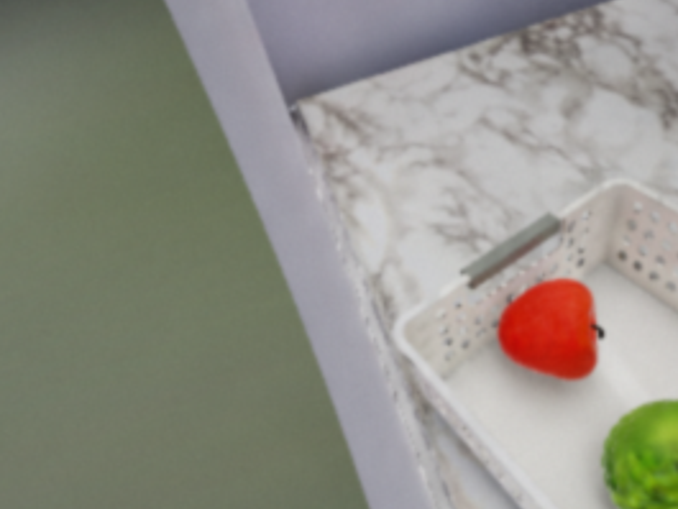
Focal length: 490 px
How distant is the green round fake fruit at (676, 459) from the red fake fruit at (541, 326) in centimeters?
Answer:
10.7
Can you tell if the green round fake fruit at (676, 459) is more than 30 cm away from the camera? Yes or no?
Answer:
no
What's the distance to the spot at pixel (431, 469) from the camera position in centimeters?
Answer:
33.0
